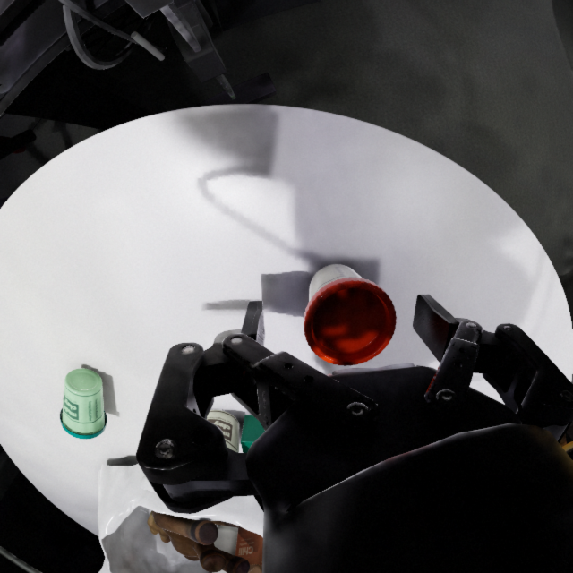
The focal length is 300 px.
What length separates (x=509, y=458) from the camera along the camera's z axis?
1.20 inches

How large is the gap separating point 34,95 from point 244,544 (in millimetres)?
607

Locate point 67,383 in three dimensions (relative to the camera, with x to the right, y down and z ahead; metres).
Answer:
(-0.194, 0.086, 0.205)

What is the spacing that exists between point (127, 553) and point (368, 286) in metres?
0.488

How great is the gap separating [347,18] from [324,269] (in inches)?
38.01

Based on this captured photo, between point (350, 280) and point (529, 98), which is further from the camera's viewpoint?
point (529, 98)

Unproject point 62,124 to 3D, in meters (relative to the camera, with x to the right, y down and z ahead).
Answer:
(-0.818, -0.589, 0.756)

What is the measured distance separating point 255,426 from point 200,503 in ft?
0.592

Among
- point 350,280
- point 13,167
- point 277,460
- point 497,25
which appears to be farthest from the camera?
point 13,167

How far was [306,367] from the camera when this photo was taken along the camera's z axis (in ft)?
0.290

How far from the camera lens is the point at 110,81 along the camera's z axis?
1.022ft

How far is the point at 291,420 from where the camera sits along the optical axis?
0.251 feet

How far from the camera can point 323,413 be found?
0.238 feet

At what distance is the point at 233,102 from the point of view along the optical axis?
2.176 feet

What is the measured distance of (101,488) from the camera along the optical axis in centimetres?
25.5

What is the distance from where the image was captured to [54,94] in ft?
0.716

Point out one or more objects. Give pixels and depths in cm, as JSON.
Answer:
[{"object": "green lid play dough container", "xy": [77, 394], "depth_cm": 20.3}, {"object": "dark curved cable", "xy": [107, 64], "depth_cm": 11.8}]

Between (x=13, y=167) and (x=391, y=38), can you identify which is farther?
(x=13, y=167)
